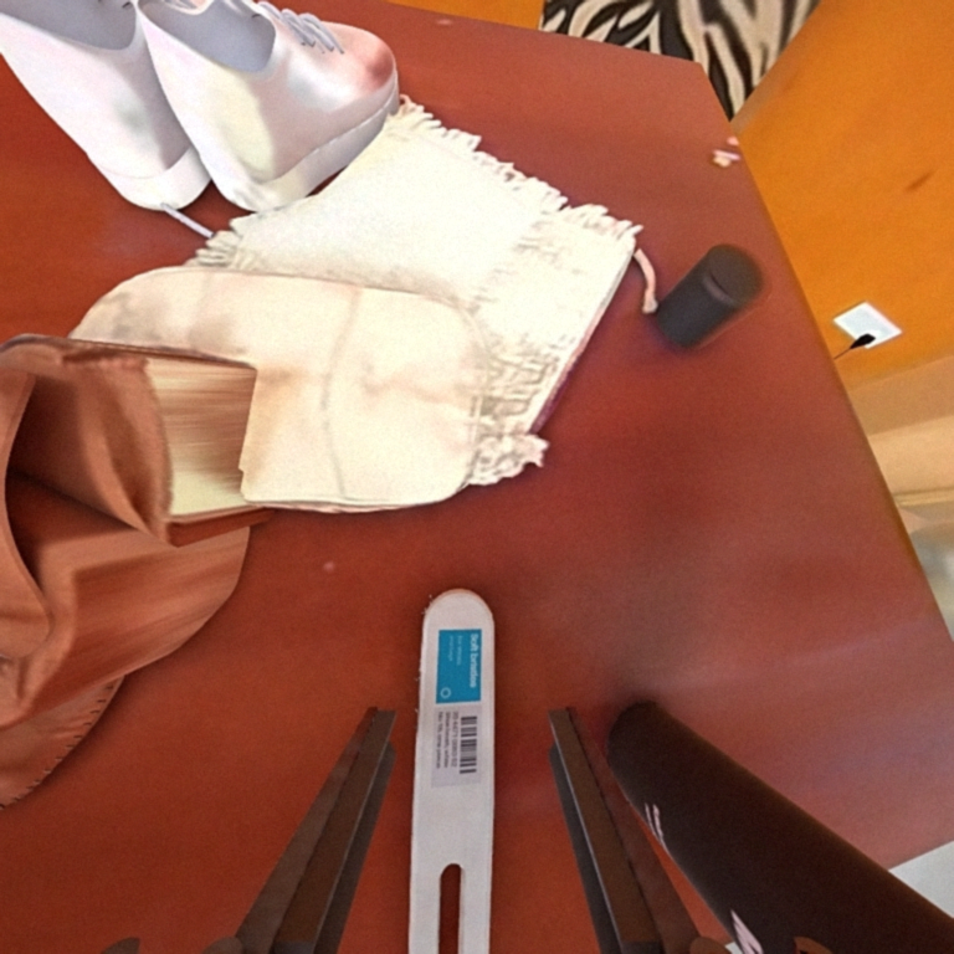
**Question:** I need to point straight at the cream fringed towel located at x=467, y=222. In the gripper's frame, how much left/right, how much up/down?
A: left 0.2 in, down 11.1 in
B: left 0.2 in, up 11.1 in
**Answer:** B

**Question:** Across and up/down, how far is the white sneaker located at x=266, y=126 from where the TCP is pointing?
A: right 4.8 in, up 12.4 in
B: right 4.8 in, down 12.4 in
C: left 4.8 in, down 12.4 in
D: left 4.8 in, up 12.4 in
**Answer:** D

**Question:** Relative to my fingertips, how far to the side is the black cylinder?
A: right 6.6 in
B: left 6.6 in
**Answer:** A

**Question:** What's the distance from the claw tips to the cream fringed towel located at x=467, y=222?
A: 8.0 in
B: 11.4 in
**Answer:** B

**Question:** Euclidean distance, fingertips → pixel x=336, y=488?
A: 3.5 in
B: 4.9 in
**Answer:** B

